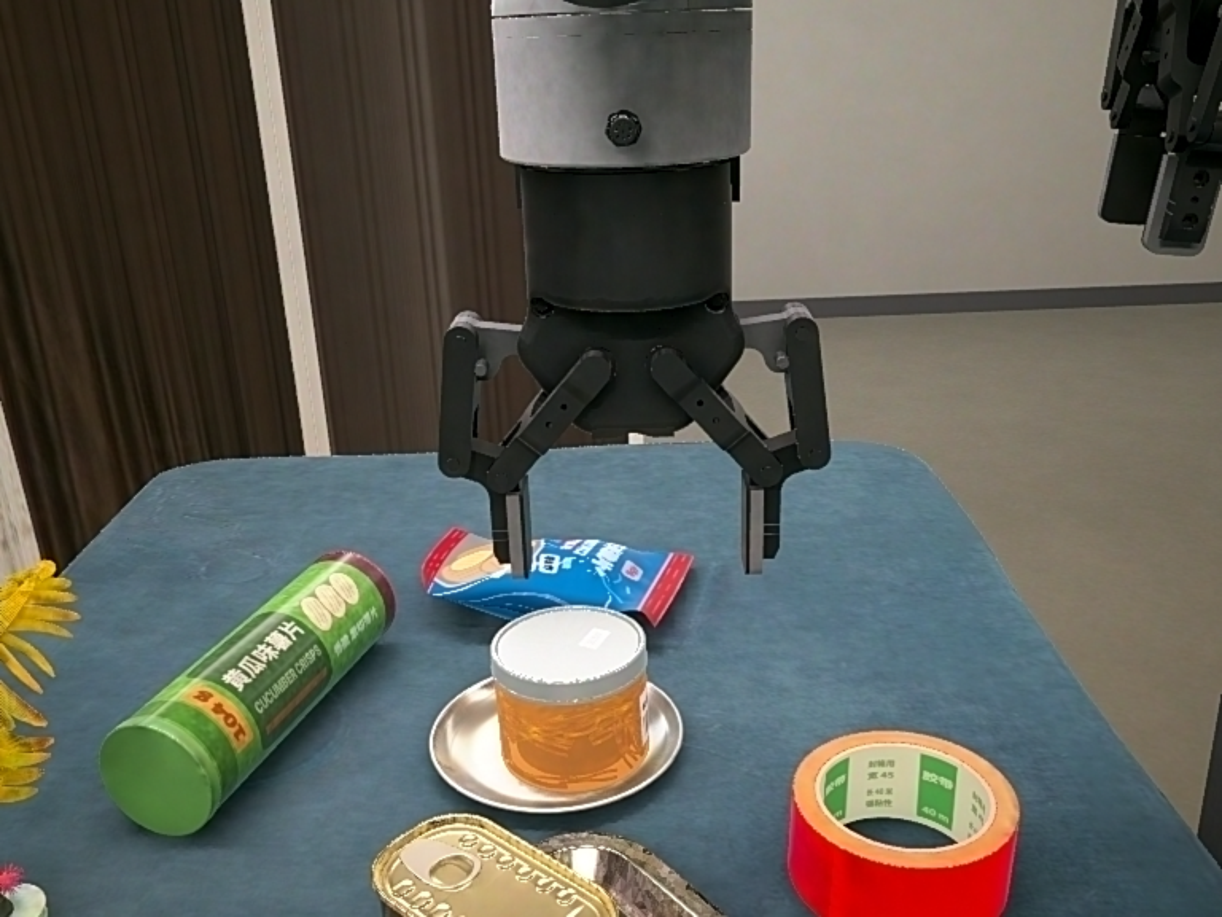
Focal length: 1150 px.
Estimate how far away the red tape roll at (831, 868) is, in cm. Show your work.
Actual size ~ 10.0 cm
Edges: (791, 823), (1017, 823)
Apparent size = 1017 - 791 = 226 px
Distance from the camera = focal length * actual size / apparent size = 1150 * 10.0 / 226 = 50.9 cm
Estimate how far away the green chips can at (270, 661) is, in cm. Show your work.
Actual size ~ 6.4 cm
Edges: (237, 627), (314, 706)
Apparent size = sqrt((314 - 237)**2 + (706 - 627)**2) = 110 px
Distance from the camera = focal length * actual size / apparent size = 1150 * 6.4 / 110 = 66.9 cm
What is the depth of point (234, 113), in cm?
137.0
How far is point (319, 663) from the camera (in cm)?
66.8
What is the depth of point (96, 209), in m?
1.191
